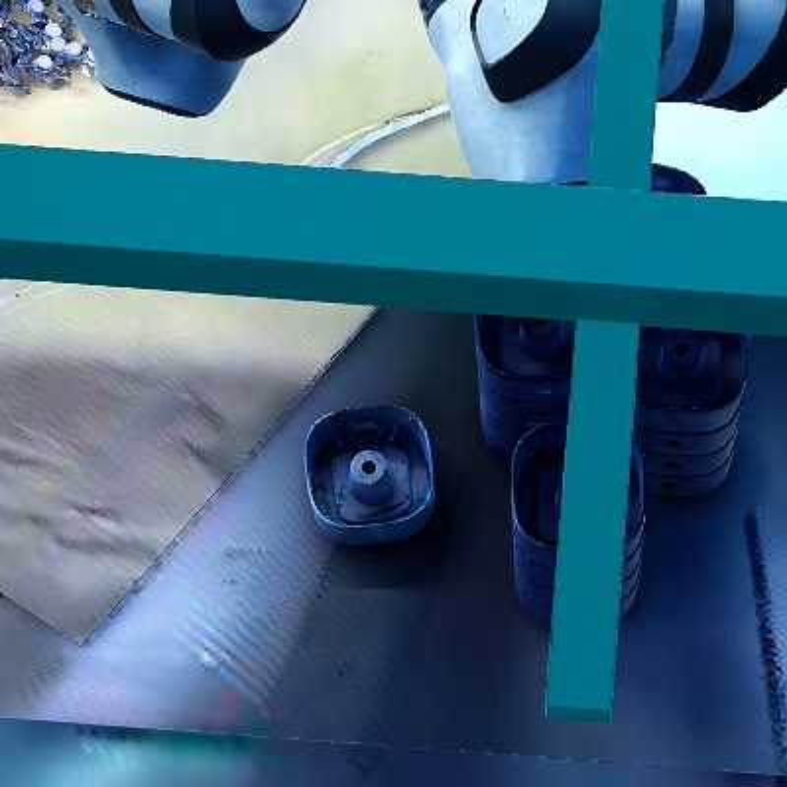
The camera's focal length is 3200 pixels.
Check whether the width of the blue-grey housing at <372, 508> is under 0.061 meters.
no

How far apart, point to point, are the blue-grey housing at <372, 508> and the white cord at <431, 113>? Reply in plain English.
Looks like 0.28 meters.

So how far away from us is the white cord in this picture? Reply in plain English.
Roughly 2.16 meters.

distance camera the blue-grey housing at <372, 508>
Reply in plain English.
The camera is 2.08 meters from the blue-grey housing at <372, 508>.

